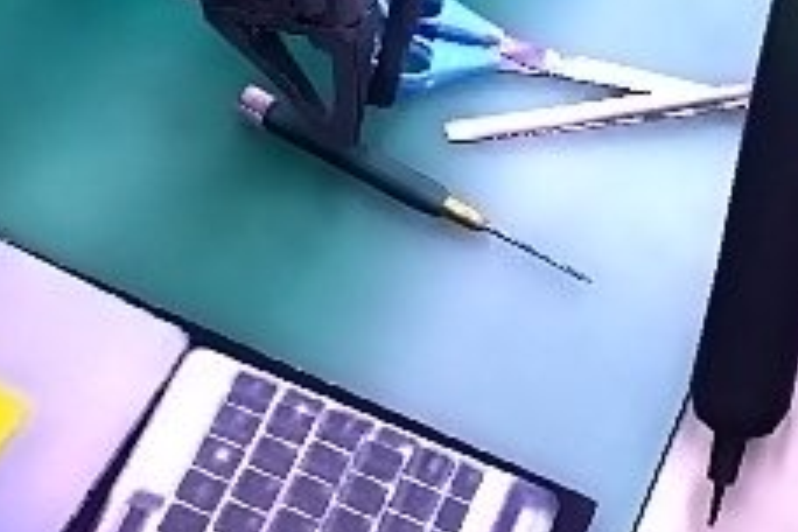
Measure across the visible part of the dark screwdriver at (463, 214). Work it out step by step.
Actual span ~ 15.2 cm
Edge pixels: (238, 98), (587, 278)
Apparent span = sqrt((587 - 238)**2 + (278 - 98)**2) = 393 px
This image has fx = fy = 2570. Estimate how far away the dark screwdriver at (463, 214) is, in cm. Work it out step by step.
Depth = focal length * actual span / apparent span = 2570 * 15.2 / 393 = 99.4 cm
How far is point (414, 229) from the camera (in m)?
0.988
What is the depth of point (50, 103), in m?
1.019
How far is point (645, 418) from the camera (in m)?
0.936
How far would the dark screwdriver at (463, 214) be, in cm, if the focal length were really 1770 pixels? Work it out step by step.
Depth = focal length * actual span / apparent span = 1770 * 15.2 / 393 = 68.5 cm
